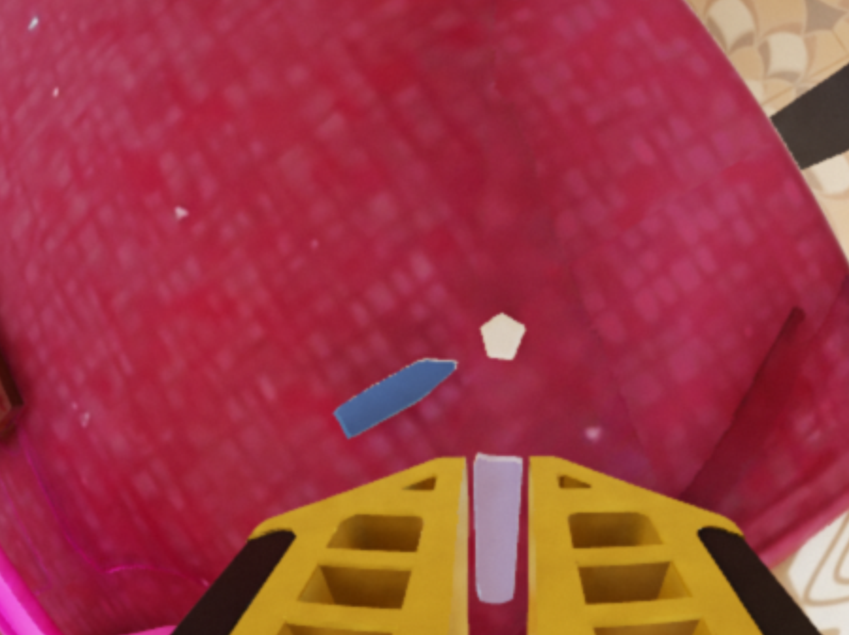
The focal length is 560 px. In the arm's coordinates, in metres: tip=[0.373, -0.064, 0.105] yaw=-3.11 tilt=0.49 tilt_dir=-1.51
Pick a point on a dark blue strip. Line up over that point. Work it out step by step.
Dark blue strip: at (414, 377)
Spot straight below the gripper: (501, 423)
Offset right in the image ≈ -0.020 m
Offset up in the image ≈ 0.012 m
Image right, in the arm's axes = (cos(yaw), sin(yaw)) = (cos(-3.11), sin(-3.11)) = (-1.000, -0.032)
Image up, in the arm's axes = (-sin(yaw), cos(yaw)) = (0.032, -1.000)
Move = offset right × image right + offset up × image up = -0.020 × (-1.000, -0.032) + 0.012 × (0.032, -1.000) = (0.020, -0.011) m
Target = tip + move = (0.373, -0.064) + (0.020, -0.011) = (0.393, -0.075) m
Length of the move = √(0.020² + (-0.011)²) = 0.023 m
Already lined up (within 0.02 m)? 0.023 ≥ 0.02, so no
